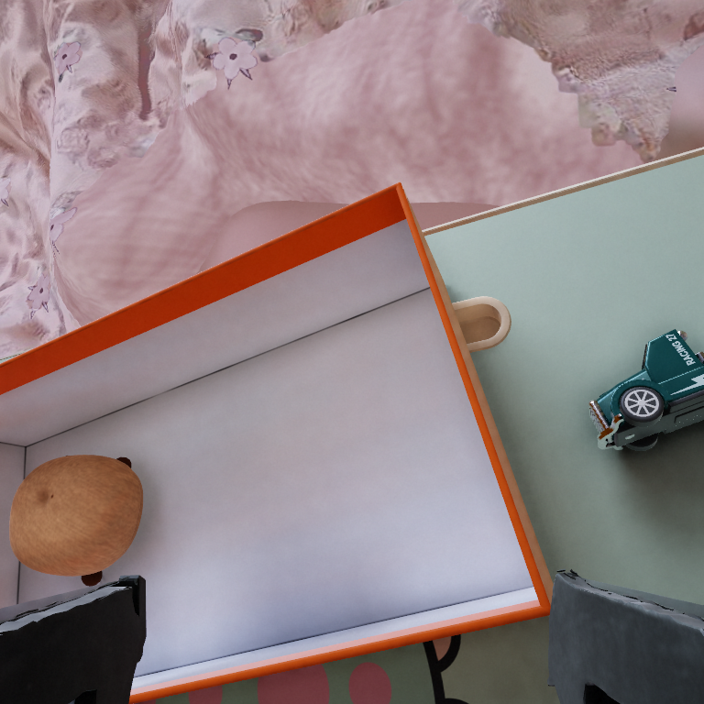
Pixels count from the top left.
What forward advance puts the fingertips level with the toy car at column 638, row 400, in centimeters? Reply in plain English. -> Measured along the approach axis, the fingertips are short of the toy car at column 638, row 400 by 8.7 cm.
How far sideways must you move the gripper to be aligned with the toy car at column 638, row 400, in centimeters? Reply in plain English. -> To line the gripper up with the toy car at column 638, row 400, it needs to move 8.8 cm right.
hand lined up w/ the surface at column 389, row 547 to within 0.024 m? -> No
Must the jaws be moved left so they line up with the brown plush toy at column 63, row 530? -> Yes
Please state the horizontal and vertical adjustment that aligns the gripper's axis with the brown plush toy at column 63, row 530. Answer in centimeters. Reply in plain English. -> To line the gripper up with the brown plush toy at column 63, row 530 in its own frame, it should move 11.9 cm left and 5.3 cm down.
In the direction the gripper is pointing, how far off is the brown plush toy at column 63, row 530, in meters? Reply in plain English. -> The forward distance from the fingertips along the gripper's axis to the brown plush toy at column 63, row 530 is 0.137 m.
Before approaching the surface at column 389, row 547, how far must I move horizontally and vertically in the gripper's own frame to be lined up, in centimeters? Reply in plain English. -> Aligning the claw with the surface at column 389, row 547 in the gripper's frame takes 1.5 cm right and 5.2 cm down.
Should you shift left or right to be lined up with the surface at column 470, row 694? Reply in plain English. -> In the photo, the surface at column 470, row 694 is found to the right of the gripper.
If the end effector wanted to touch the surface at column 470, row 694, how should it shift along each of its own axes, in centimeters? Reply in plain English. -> Measured from the fingertips in the gripper's frame, the surface at column 470, row 694 lies 4.1 cm right, 8.9 cm down and 9.1 cm forward.
